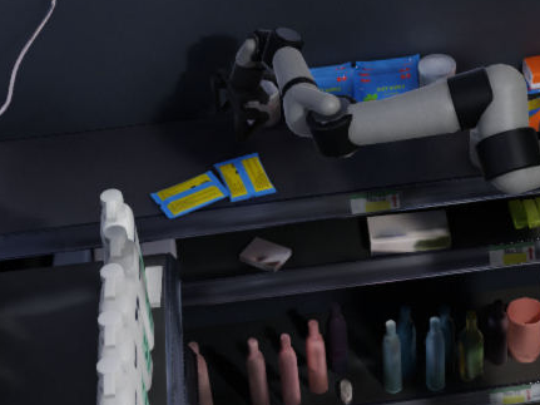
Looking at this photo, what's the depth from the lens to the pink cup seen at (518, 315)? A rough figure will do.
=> Depth: 10 feet.
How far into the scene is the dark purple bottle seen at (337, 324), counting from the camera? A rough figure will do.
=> 10 feet, roughly.
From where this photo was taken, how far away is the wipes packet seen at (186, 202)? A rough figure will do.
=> Somewhere near 8 feet.
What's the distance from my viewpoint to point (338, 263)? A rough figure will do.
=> Approximately 9 feet.
